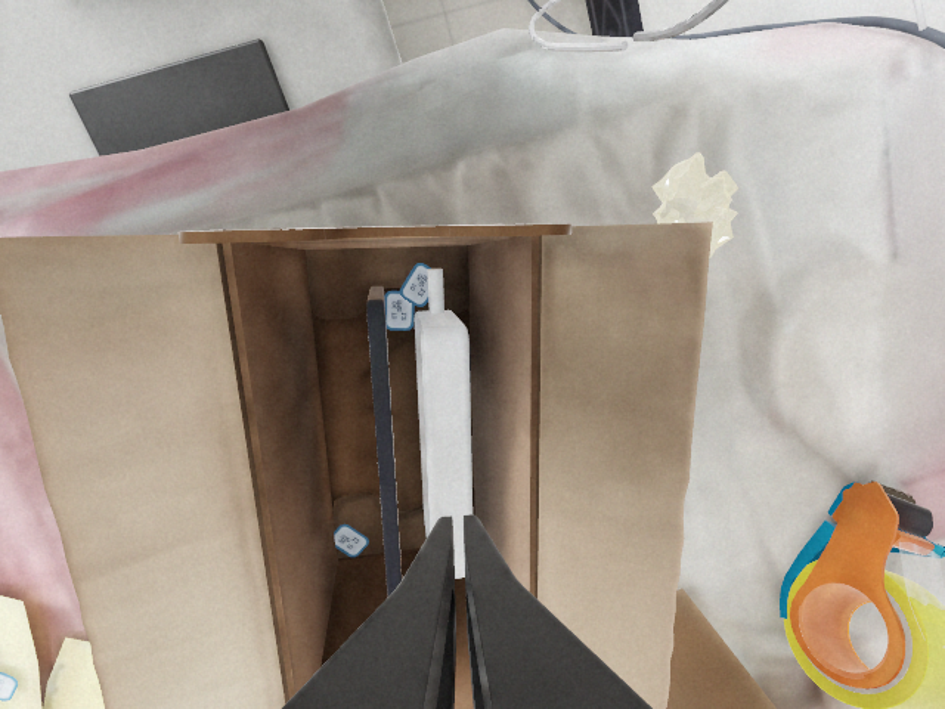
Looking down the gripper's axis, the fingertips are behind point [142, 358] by 4.1 centimetres.
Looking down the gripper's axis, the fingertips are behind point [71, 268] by 3.9 centimetres.
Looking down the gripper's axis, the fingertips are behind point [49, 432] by 2.7 centimetres.
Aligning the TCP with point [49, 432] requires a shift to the left.
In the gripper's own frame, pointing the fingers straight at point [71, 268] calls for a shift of 10.1 centimetres left and 5.8 centimetres up.
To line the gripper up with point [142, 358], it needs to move 9.0 centimetres left.
